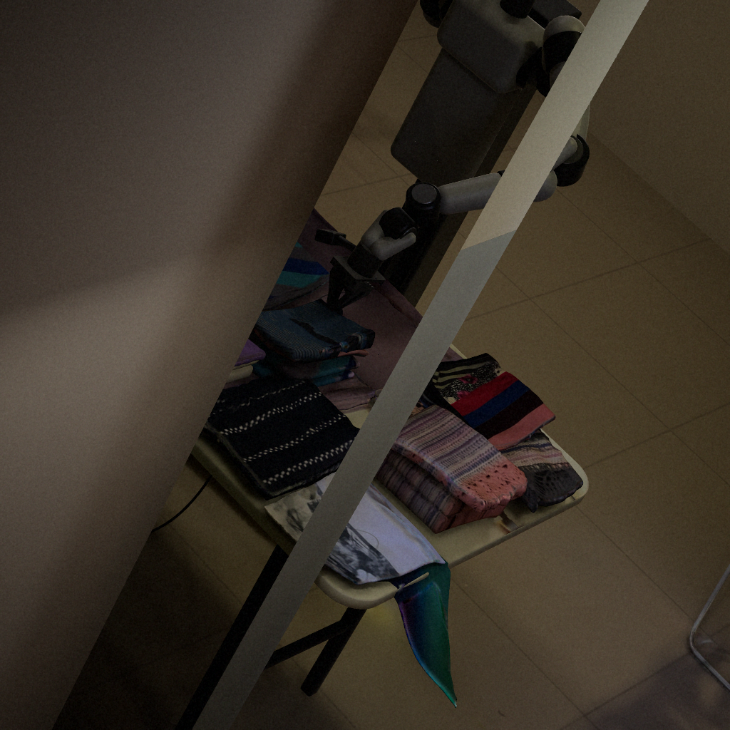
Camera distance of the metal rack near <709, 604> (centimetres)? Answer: 495
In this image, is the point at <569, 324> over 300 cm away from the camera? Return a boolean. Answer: True
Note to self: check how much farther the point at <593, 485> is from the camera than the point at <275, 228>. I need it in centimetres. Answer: 214
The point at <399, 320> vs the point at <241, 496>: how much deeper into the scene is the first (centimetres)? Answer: 56
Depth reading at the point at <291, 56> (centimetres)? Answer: 285
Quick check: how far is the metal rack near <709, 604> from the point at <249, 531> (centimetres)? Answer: 111
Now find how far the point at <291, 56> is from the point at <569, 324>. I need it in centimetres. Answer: 304
